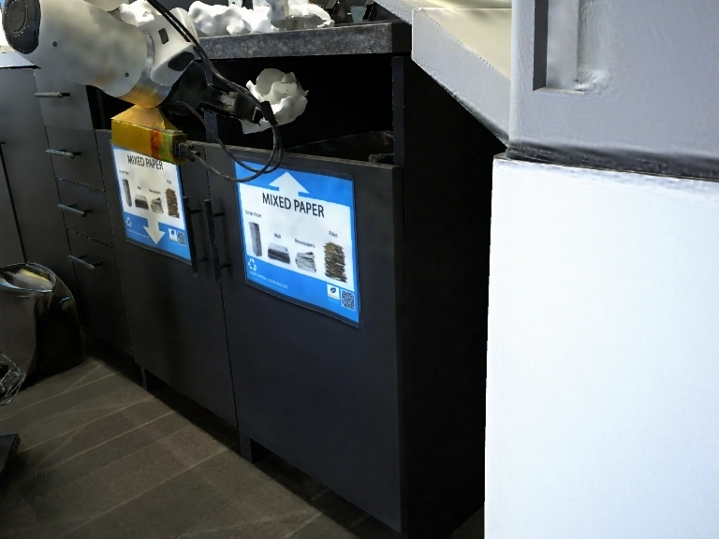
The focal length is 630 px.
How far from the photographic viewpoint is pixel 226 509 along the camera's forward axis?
1230mm

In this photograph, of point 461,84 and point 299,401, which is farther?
point 299,401

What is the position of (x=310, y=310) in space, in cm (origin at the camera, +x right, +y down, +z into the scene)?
(-8.1, 6.7, 104.6)

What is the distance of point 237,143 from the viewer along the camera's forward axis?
46.01 inches

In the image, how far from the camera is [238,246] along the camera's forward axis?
3.773ft

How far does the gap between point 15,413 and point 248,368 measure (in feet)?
2.471

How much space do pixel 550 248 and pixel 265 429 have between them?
993mm

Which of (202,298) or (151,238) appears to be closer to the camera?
(202,298)

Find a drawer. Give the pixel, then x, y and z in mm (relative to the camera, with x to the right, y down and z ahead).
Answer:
[90, 218], at (-685, -130, 1613)

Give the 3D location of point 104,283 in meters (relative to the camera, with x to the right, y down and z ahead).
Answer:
(-0.670, 0.036, 1.663)

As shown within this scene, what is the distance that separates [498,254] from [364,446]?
28.03 inches

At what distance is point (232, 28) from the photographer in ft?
4.270

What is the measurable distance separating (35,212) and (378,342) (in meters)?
1.410

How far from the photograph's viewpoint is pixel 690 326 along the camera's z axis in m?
0.326

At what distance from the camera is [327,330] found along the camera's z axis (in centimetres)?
102.8

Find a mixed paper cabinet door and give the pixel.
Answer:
(327, 402)

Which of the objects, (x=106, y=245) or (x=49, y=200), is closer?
(x=106, y=245)

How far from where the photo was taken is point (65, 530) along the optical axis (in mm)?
1191

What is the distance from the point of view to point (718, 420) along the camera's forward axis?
329 mm
